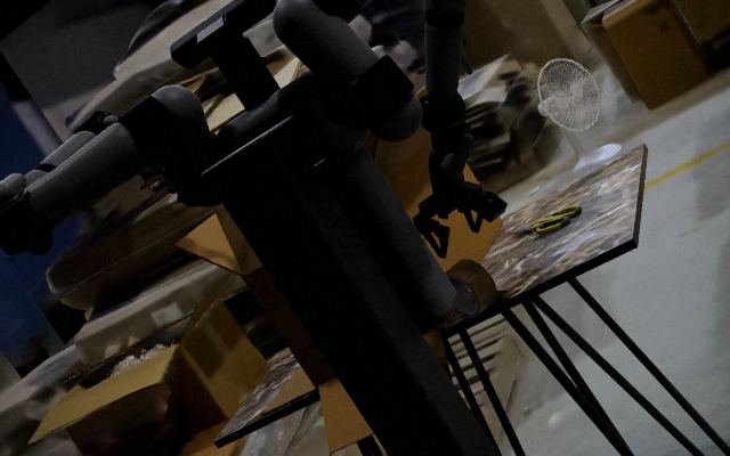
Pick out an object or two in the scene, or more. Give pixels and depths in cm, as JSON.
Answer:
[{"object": "open cardboard box", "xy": [121, 418], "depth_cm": 292.7}]

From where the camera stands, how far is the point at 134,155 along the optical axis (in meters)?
1.417

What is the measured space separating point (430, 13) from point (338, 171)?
1.068ft

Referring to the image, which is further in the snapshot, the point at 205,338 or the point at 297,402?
the point at 205,338

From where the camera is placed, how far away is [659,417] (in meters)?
2.214

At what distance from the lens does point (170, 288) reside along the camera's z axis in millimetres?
3154

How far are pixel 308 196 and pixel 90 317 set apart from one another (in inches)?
88.28

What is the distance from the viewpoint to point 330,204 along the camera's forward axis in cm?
138.1

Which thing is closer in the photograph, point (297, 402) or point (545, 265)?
point (545, 265)

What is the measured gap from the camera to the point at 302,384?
1.980 metres

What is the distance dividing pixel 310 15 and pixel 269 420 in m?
0.882

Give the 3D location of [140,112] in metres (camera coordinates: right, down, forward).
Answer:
(-0.315, -0.163, 1.425)

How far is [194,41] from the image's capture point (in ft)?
4.831

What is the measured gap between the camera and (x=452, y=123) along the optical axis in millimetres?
1663

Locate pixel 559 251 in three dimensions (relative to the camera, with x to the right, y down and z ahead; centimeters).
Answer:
(34.6, 4.2, 180.5)

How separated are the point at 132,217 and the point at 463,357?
4.214 ft

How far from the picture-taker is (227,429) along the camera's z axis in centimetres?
202.8
